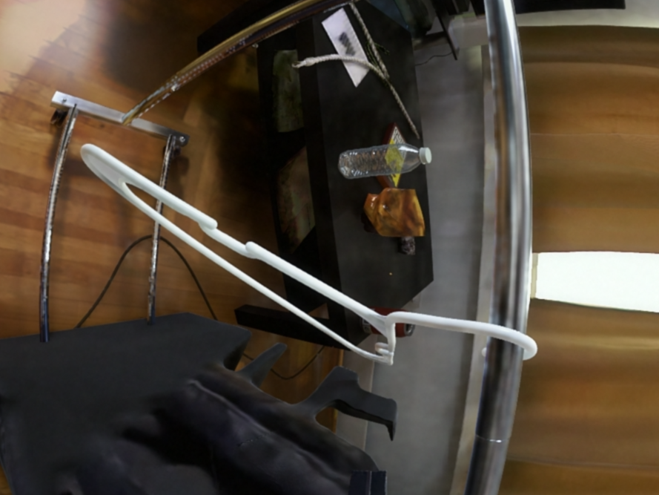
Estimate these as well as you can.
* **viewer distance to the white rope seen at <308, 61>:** 56.8 centimetres
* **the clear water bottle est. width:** 6.2 centimetres
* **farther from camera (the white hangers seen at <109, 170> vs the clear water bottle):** the clear water bottle
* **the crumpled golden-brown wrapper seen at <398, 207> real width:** 13.1 centimetres
